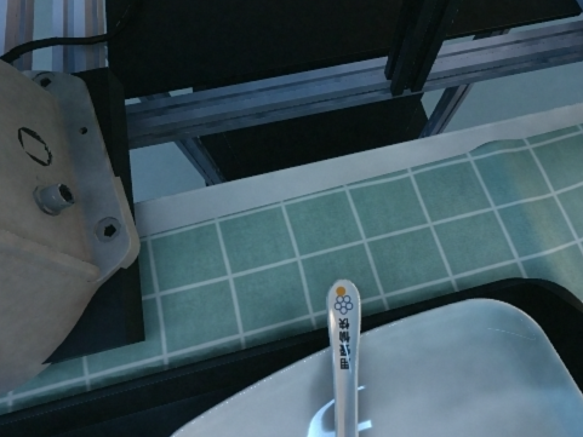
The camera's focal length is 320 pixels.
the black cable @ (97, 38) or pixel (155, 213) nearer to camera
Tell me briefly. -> That's pixel (155, 213).
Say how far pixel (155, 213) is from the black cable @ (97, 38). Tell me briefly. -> ~7.7 inches
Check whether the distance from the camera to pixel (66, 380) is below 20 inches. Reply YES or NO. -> YES
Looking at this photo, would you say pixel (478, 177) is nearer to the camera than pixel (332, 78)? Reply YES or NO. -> YES
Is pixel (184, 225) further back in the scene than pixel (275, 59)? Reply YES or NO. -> NO
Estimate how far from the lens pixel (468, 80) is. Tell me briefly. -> Close to 13.1 inches.
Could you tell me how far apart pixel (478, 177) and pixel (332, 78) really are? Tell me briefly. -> ~6.9 inches
